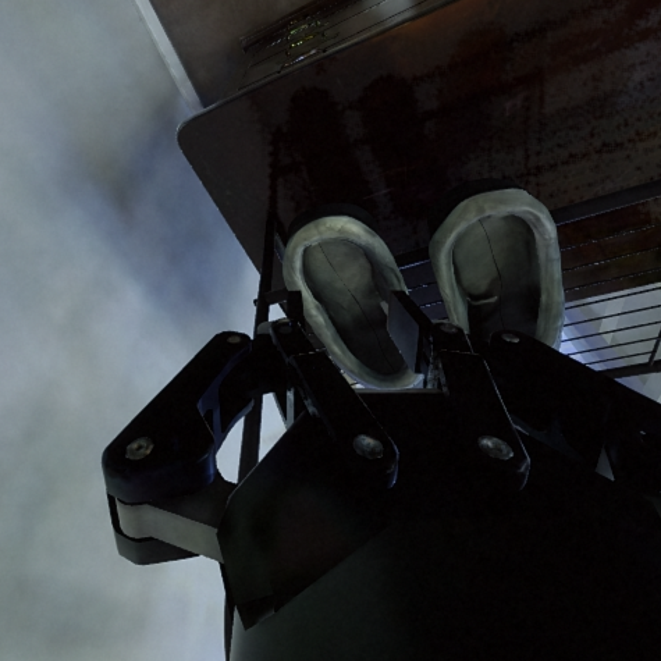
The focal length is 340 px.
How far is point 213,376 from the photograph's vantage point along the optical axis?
100 millimetres

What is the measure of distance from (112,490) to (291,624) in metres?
0.050

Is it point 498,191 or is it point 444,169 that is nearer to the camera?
point 498,191

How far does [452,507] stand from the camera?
7.7 cm

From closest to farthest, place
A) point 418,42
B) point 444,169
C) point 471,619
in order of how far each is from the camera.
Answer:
point 471,619 → point 418,42 → point 444,169

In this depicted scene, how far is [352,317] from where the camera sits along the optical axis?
1.137 feet

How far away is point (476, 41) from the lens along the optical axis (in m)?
0.294

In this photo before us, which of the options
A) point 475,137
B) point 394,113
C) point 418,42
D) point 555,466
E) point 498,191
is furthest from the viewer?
point 475,137

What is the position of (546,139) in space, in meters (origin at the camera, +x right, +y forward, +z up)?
(0.242, 0.386, 0.225)

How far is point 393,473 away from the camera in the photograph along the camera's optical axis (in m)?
0.076

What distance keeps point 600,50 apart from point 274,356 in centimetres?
44.5

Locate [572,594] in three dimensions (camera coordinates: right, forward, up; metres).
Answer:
(0.020, 0.040, -0.021)

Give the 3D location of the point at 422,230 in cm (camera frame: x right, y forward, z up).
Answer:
(12.2, 47.3, 14.9)

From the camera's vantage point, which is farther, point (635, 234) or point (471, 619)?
point (635, 234)

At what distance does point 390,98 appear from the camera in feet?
1.070

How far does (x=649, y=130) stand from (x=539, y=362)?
1.515 ft

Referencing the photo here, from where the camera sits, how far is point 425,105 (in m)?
0.337

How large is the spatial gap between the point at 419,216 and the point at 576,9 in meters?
0.242

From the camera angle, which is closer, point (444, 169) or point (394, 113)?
point (394, 113)

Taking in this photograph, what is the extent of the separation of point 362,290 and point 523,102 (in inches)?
10.85

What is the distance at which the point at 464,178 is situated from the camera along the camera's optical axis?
415mm

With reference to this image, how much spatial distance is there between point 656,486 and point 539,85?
1.327ft

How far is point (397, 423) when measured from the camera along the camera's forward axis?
0.306 feet
